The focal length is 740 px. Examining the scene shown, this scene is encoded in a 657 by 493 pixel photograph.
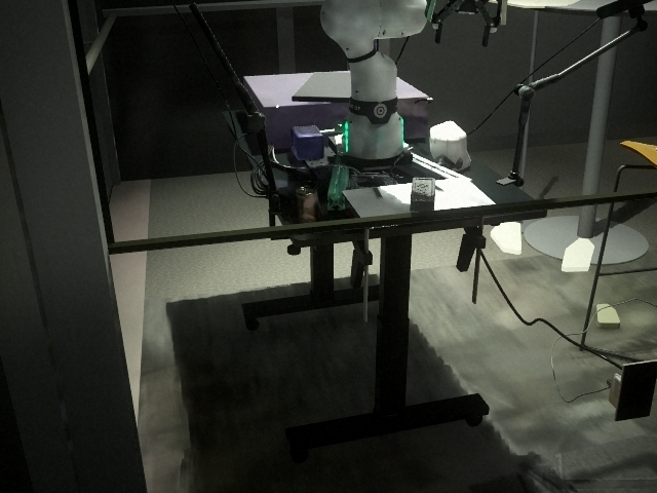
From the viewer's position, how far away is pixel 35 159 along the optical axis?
1073 millimetres

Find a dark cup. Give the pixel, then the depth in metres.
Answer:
[302, 206], 1.616 metres

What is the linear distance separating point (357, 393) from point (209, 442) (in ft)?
1.577

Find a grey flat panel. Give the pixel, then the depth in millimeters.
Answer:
(331, 90), 2112 millimeters

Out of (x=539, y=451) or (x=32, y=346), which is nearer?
(x=32, y=346)

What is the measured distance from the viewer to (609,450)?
204.0 cm

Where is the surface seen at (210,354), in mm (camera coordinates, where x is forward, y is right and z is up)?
(2532, -401, -370)

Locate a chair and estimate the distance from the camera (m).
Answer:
(616,272), 2.361 m

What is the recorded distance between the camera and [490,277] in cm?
300.4

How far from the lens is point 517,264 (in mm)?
3110

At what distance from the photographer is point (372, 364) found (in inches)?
96.69

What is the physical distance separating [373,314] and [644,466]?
108.2 cm

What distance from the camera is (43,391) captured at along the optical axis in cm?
120.3

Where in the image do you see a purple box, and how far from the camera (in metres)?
(310, 144), 1.957 metres

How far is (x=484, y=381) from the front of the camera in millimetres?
2350

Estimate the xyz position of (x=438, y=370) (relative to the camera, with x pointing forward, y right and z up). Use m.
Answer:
(2.414, 0.359, -0.403)

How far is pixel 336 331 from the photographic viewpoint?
2653 millimetres

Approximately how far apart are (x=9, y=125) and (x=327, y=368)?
1571 mm

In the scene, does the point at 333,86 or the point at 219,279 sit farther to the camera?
the point at 219,279

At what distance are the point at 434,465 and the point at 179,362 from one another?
954mm

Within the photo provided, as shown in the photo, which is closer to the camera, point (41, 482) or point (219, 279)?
point (41, 482)
